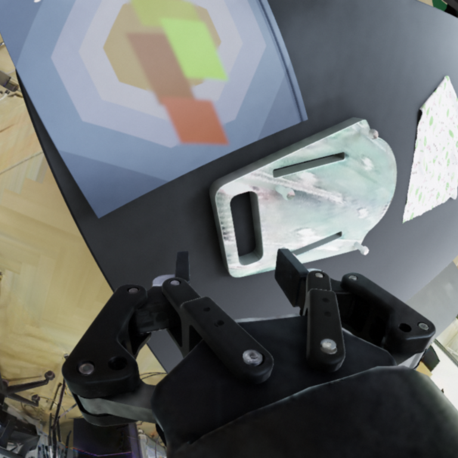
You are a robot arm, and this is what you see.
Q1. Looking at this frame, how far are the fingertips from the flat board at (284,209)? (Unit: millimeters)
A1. 135 millimeters

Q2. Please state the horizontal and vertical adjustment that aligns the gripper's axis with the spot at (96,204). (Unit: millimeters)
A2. left by 101 millimeters, up by 28 millimeters

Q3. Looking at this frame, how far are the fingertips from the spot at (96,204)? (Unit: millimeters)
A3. 116 millimeters

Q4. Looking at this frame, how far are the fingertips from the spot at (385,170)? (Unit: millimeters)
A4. 285 millimeters

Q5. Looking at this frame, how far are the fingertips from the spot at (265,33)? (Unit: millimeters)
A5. 185 millimeters

